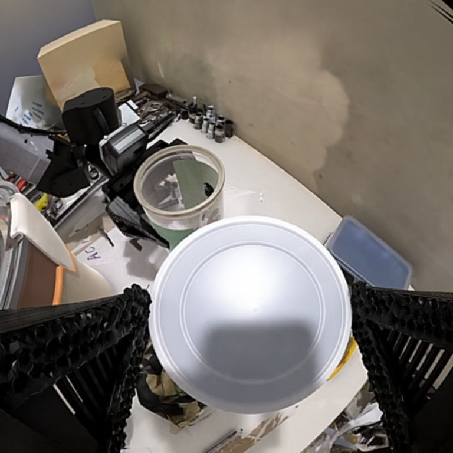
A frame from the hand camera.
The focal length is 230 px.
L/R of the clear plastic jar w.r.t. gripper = Left.
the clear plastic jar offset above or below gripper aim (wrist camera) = Up by 4.1 centimetres.
